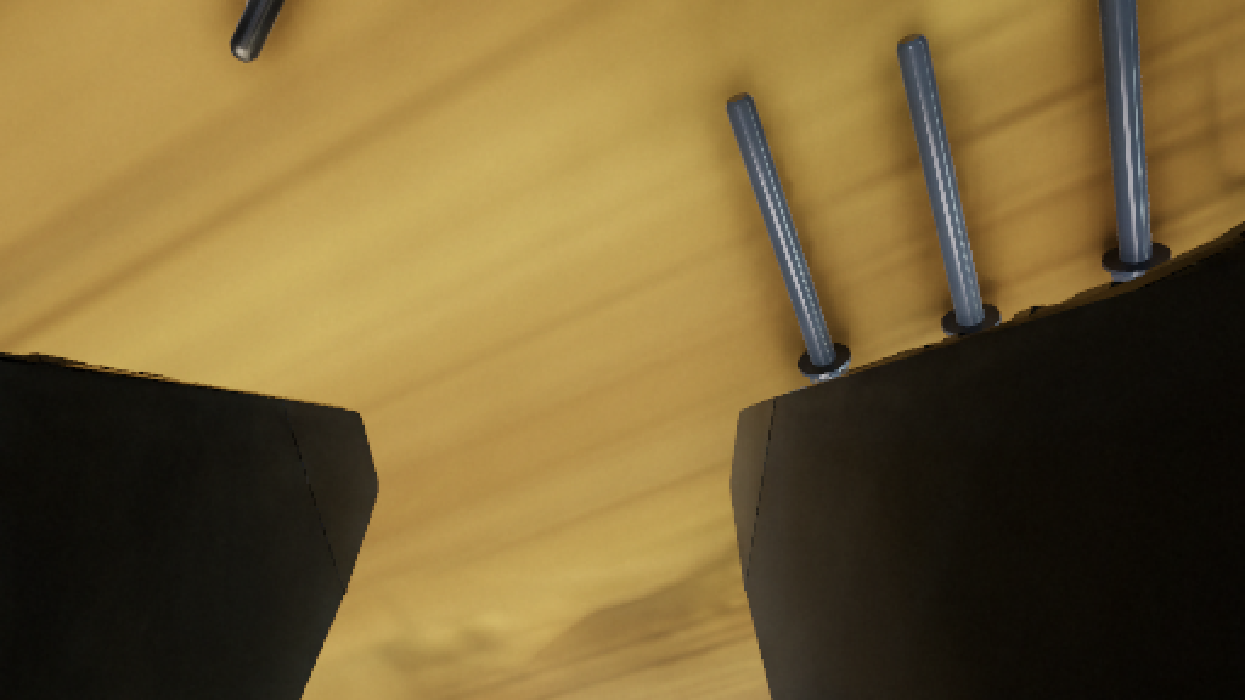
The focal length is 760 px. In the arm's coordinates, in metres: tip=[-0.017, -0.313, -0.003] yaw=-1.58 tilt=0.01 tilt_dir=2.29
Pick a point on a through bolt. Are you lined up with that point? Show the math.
Through bolt: pixel (1124, 137)
Where the gripper would land: (577, 174)
Gap right in the picture: about 0.090 m
Gap up in the picture: about 0.009 m
Picture right, in the arm's axes = (cos(yaw), sin(yaw)) = (cos(-1.58), sin(-1.58)) = (-0.009, -1.000)
Picture up, in the arm's axes = (-sin(yaw), cos(yaw)) = (1.000, -0.009)
Move = gap right * picture right + gap up * picture up = 0.090 * (-0.009, -1.000) + 0.009 * (1.000, -0.009) = (0.008, -0.090) m
Target = tip + move = (-0.017, -0.313) + (0.008, -0.090) = (-0.009, -0.403) m
Distance to move = sqrt(0.008^2 + (-0.090)^2) = 0.090 m
Lined up (within 0.02 m)? 0.090 >= 0.02, so no
